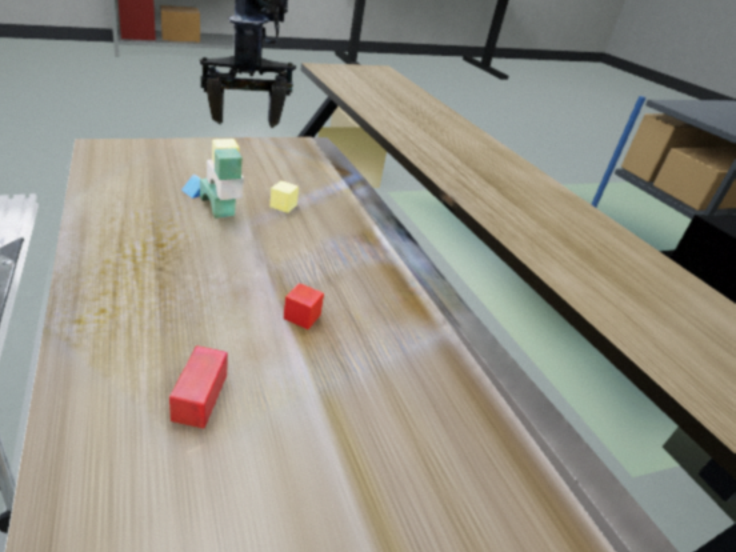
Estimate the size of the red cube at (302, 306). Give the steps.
Real span: about 3.9 cm
Edge pixels: (295, 323), (310, 288)
Apparent span = sqrt((310 - 295)^2 + (323 - 288)^2) = 38 px
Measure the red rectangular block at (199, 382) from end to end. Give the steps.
Real span: about 6.6 cm
Edge pixels: (182, 423), (214, 349)
Apparent span = sqrt((214 - 182)^2 + (423 - 349)^2) = 81 px
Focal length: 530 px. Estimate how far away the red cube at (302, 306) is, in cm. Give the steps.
Distance = focal length * real span / apparent span = 530 * 3.9 / 38 = 54.4 cm
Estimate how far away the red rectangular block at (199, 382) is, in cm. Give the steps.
Distance = focal length * real span / apparent span = 530 * 6.6 / 81 = 43.2 cm
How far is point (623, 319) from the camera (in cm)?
38.5
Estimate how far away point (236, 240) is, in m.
0.666
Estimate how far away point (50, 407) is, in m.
0.429
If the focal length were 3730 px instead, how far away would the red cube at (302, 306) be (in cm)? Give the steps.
Distance = focal length * real span / apparent span = 3730 * 3.9 / 38 = 382.8 cm
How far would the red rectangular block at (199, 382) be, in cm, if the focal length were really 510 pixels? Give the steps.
Distance = focal length * real span / apparent span = 510 * 6.6 / 81 = 41.6 cm
